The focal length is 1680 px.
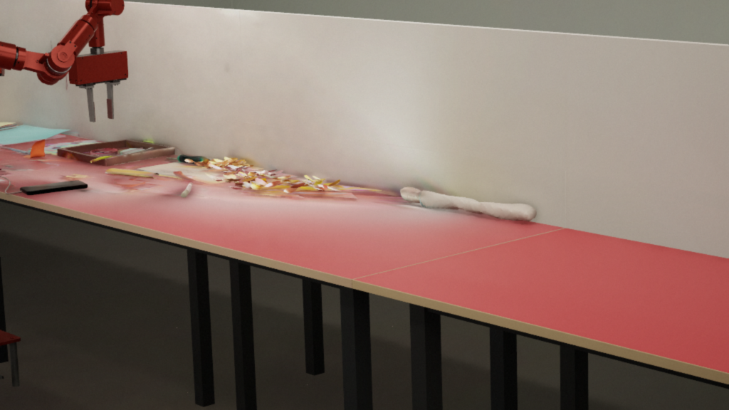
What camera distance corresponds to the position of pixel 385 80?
3855 mm

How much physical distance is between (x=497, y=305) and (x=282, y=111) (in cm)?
138.6

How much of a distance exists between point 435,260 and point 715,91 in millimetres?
619

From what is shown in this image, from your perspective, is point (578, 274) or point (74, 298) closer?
point (578, 274)

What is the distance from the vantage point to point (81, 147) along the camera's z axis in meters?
4.604

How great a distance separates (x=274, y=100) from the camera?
4.183 m

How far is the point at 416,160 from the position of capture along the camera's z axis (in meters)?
3.819

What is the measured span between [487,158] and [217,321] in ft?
7.408

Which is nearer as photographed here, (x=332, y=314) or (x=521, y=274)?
(x=521, y=274)

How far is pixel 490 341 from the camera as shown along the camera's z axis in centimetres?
356.3

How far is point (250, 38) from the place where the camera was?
4217 millimetres

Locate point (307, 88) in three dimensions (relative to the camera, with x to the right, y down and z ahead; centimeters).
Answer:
(-13.9, -28.2, 407.7)

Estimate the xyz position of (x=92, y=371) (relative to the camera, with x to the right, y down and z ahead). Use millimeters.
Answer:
(-838, 514, 5178)

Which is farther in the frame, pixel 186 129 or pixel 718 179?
pixel 186 129

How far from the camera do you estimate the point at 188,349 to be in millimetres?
5390

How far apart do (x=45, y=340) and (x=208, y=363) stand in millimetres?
960

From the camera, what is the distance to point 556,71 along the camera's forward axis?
3.451 metres
